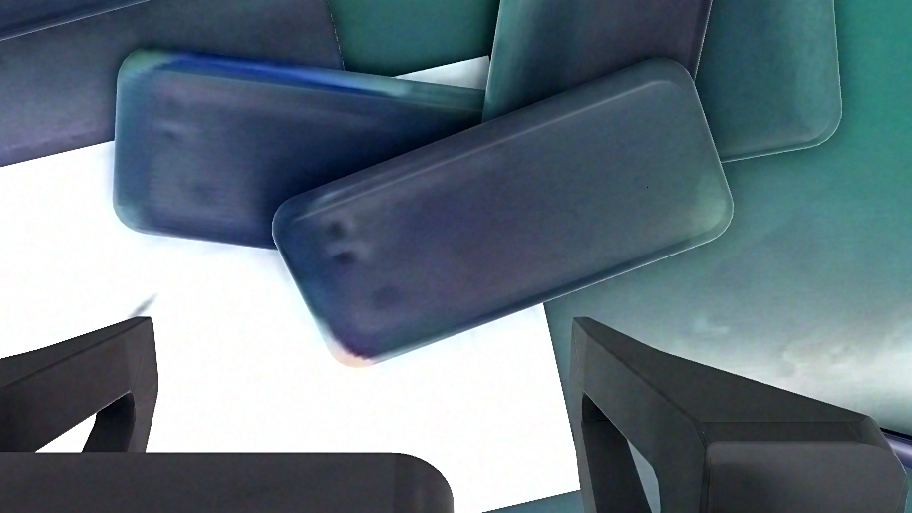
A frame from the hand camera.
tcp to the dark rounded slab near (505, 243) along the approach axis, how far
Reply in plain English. For the fingertips to be even with the dark rounded slab near (505, 243), the arm must advance 11.1 centimeters.
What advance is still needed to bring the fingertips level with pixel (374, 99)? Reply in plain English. The along-axis distance from the fingertips to pixel (374, 99) works out to 12.6 centimeters.
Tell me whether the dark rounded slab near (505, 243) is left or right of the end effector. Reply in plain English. The dark rounded slab near (505, 243) is positioned to the gripper's right.
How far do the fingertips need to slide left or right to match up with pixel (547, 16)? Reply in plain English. Taken left-right from the claw, pixel (547, 16) is located 4.1 centimeters right.
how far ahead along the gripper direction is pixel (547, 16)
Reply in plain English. Ignoring sideways offset, pixel (547, 16) is ahead of the fingertips along the gripper's pointing direction by 11.9 centimeters.
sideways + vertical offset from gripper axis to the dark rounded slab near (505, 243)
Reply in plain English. The alignment correction needed for the dark rounded slab near (505, 243) in the gripper's own frame is 3.1 centimeters right and 3.3 centimeters down.
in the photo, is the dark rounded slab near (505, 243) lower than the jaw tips No.
